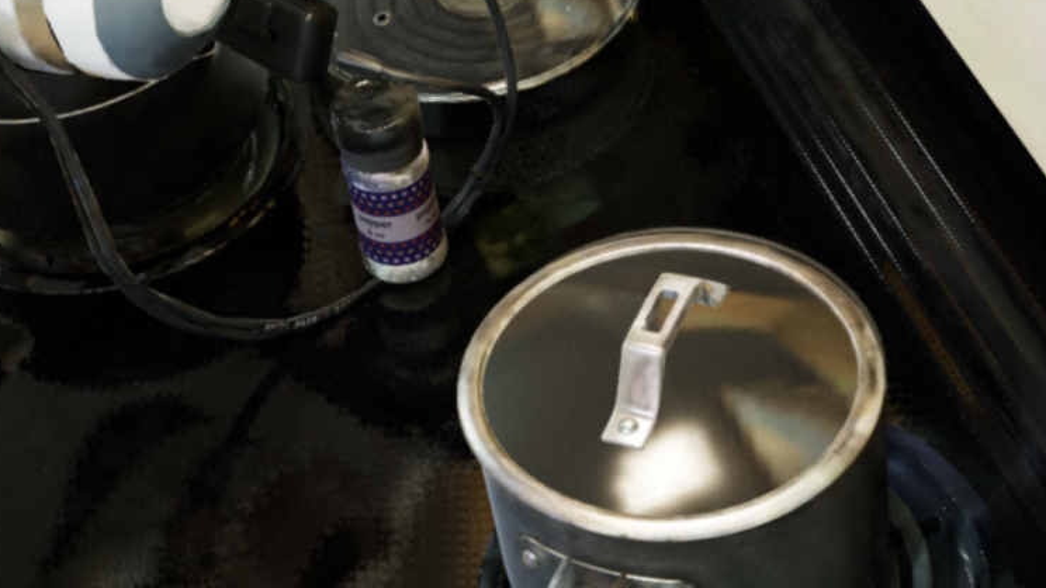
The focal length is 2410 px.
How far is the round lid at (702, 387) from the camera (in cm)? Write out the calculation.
Physical size ≈ 17.7 cm
Opposite edges: (456, 387), (883, 387)
Size in pixels = 883 - 456 = 427 px
Depth = focal length · physical size / size in pixels = 2410 · 17.7 / 427 = 99.9 cm
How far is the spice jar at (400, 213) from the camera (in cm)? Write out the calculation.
Physical size ≈ 4.3 cm
Opposite edges: (355, 223), (438, 206)
Size in pixels = √((438 - 355)² + (223 - 206)²) = 85 px
Depth = focal length · physical size / size in pixels = 2410 · 4.3 / 85 = 121.9 cm
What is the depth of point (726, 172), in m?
1.279
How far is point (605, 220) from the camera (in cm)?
126.7
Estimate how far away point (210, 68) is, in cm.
126.3
